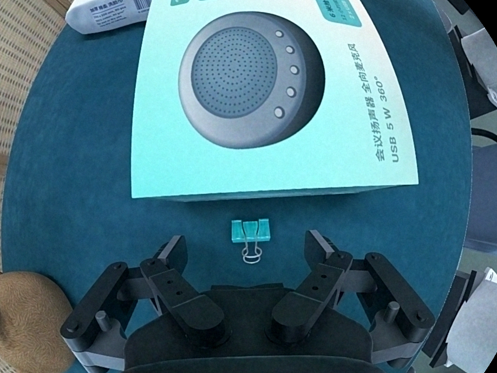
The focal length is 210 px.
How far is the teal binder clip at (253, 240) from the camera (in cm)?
17.6
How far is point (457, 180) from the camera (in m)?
0.161
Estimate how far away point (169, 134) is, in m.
0.103
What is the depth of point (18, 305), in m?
0.123
